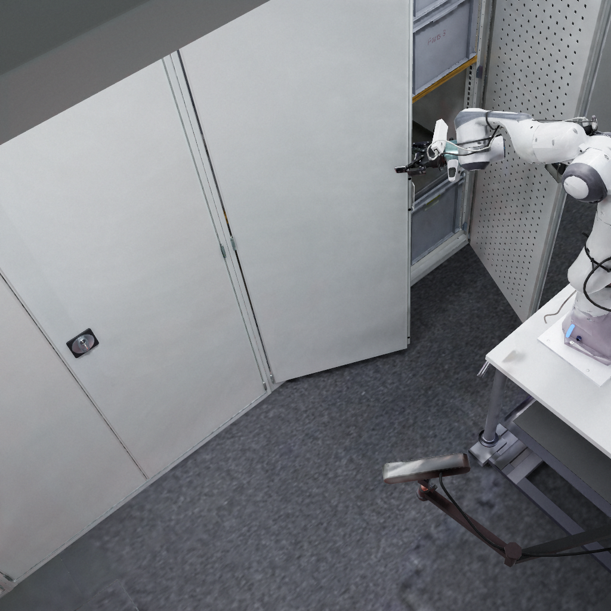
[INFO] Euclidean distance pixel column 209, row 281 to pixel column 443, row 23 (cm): 124
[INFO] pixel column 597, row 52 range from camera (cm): 206
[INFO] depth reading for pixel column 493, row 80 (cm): 273
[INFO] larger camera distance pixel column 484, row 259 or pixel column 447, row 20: pixel column 484, row 259
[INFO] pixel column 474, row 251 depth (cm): 357
